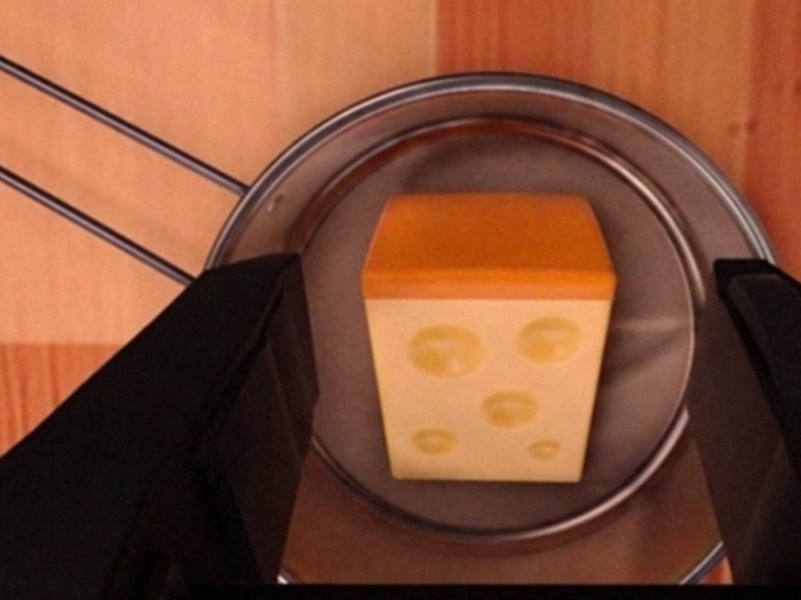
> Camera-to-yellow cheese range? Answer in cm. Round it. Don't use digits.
Eleven centimetres.
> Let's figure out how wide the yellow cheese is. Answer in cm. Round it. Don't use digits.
Four centimetres.
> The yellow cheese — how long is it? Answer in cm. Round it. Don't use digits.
Six centimetres.
